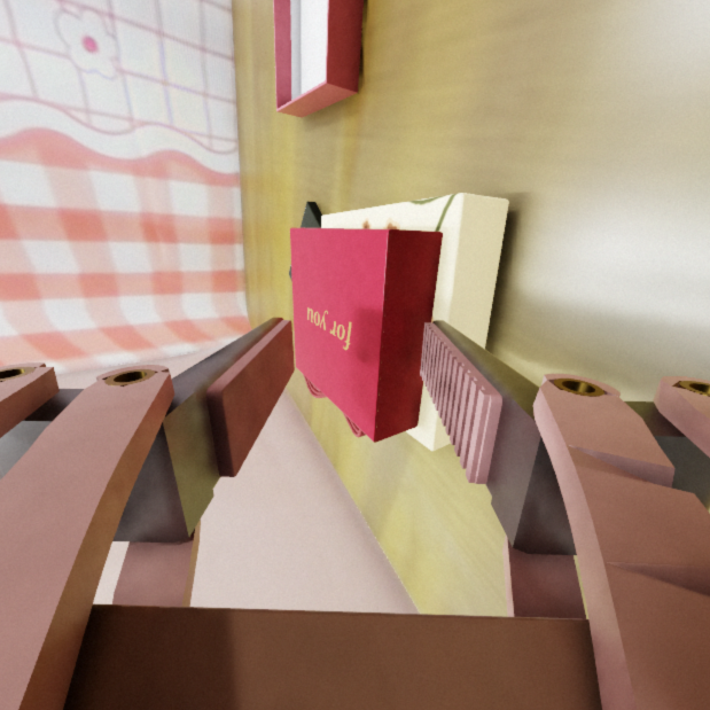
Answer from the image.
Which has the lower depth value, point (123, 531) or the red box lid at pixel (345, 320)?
Point (123, 531) is closer.
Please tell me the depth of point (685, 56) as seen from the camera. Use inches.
About 3.0 in from the camera.
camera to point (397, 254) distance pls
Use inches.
Depth: 4.0 in.
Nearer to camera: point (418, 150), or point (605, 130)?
That would be point (605, 130).
